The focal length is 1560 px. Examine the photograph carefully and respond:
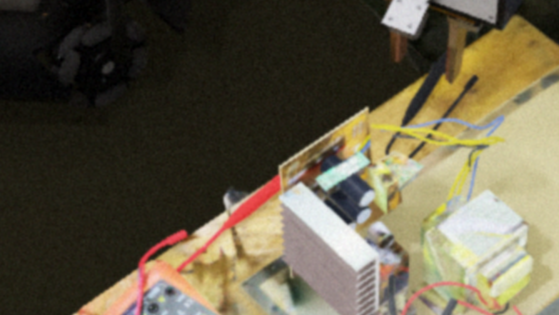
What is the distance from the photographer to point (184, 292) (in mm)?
1178

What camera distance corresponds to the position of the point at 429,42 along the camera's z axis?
1528 millimetres

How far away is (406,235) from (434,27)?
0.371 metres

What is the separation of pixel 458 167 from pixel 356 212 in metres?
0.169

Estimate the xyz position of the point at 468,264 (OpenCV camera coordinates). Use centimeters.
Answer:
(13.7, 7.8, 113.6)

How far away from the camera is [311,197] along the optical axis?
1.105 metres

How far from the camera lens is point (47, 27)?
1984 millimetres

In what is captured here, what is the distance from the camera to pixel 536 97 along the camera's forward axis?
4.308 feet

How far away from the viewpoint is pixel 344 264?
3.538 ft

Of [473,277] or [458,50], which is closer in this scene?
[473,277]

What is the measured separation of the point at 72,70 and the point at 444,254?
0.919 m

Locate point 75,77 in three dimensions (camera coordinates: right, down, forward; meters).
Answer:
(-0.259, -0.102, 1.994)

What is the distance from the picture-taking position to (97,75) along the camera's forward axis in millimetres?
1998

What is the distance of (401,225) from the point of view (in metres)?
1.232

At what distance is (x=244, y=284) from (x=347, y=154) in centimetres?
13.8

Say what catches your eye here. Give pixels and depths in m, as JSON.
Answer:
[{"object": "beige rectangular board", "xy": [538, 177], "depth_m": 1.258}, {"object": "black multimeter probe", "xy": [407, 117], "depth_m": 1.311}]

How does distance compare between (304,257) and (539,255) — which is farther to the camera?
(539,255)
